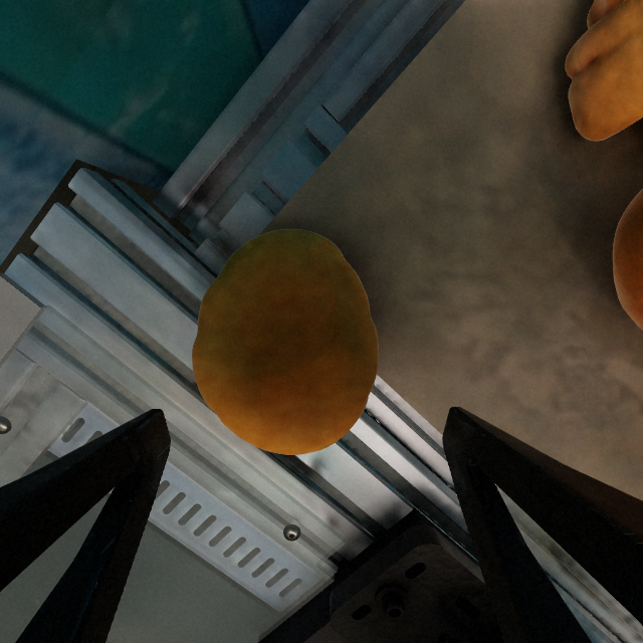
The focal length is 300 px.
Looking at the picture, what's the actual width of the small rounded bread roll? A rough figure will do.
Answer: Roughly 6 centimeters.
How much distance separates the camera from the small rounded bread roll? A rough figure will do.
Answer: It's 10 centimeters away.
